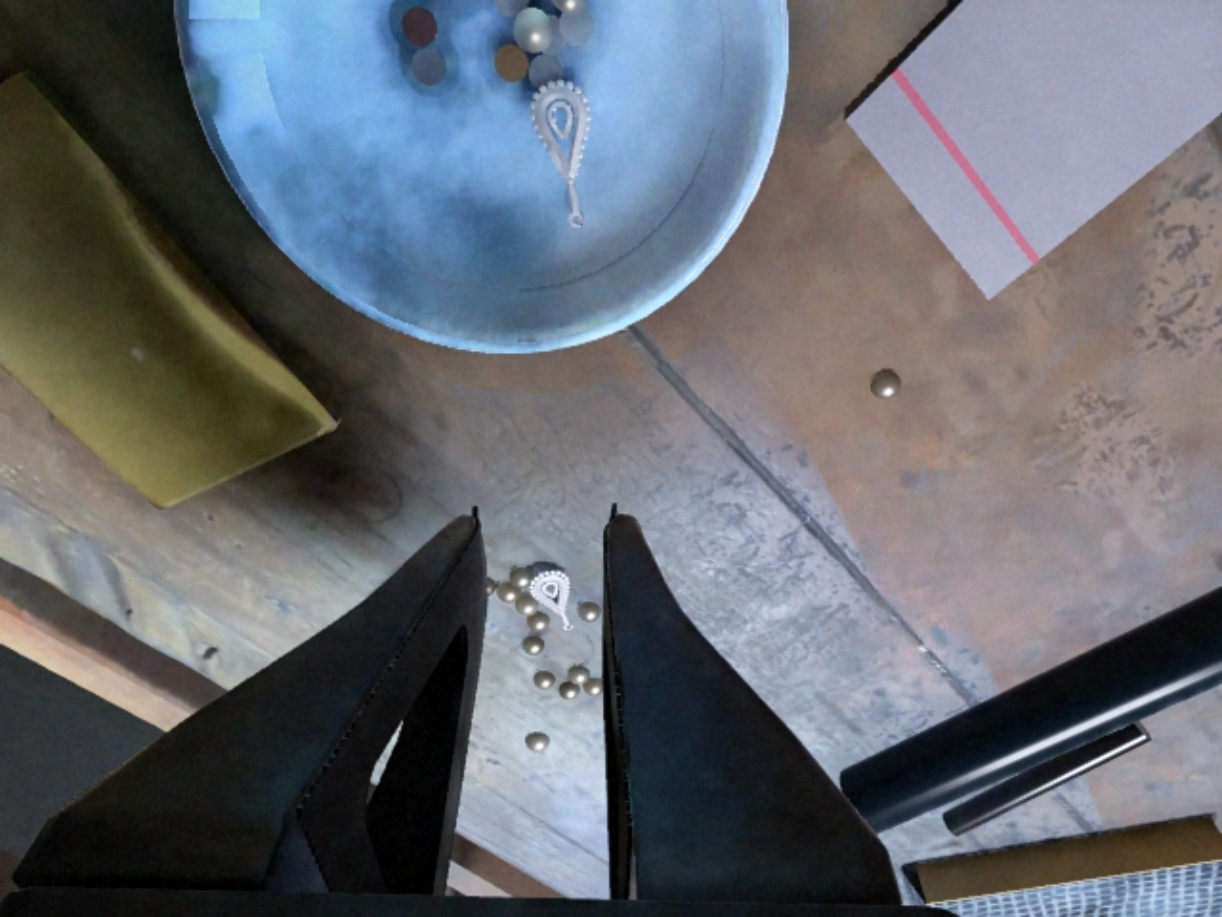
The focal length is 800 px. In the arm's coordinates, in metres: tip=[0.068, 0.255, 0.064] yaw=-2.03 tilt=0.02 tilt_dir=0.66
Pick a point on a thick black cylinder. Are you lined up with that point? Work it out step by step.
Thick black cylinder: pixel (1188, 660)
Going straight down, the gripper lands at: (567, 371)
Offset right in the image ~ 0.158 m
Offset up in the image ~ -0.073 m
Image right, in the arm's axes = (cos(yaw), sin(yaw)) = (cos(-2.03), sin(-2.03)) = (-0.443, -0.896)
Image up, in the arm's axes = (-sin(yaw), cos(yaw)) = (0.896, -0.443)
Move = offset right * image right + offset up * image up = 0.158 * (-0.443, -0.896) + (-0.073) * (0.896, -0.443) = (-0.135, -0.109) m
New position = tip + move = (0.068, 0.255) + (-0.135, -0.109) = (-0.067, 0.146) m
Distance to move = sqrt((-0.135)**2 + (-0.109)**2) = 0.174 m
Lined up (within 0.02 m)? 0.174 >= 0.02, so no
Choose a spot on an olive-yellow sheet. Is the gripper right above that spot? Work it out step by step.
Olive-yellow sheet: pixel (140, 300)
Going straight down, the gripper lands at: (567, 371)
Offset right in the image ~ -0.089 m
Offset up in the image ~ 0.018 m
Image right, in the arm's axes = (cos(yaw), sin(yaw)) = (cos(-2.03), sin(-2.03)) = (-0.443, -0.896)
Image up, in the arm's axes = (-sin(yaw), cos(yaw)) = (0.896, -0.443)
Move = offset right * image right + offset up * image up = -0.089 * (-0.443, -0.896) + 0.018 * (0.896, -0.443) = (0.056, 0.072) m
New position = tip + move = (0.068, 0.255) + (0.056, 0.072) = (0.124, 0.327) m
Distance to move = sqrt(0.056**2 + 0.072**2) = 0.091 m
Lined up (within 0.02 m)? 0.091 >= 0.02, so no
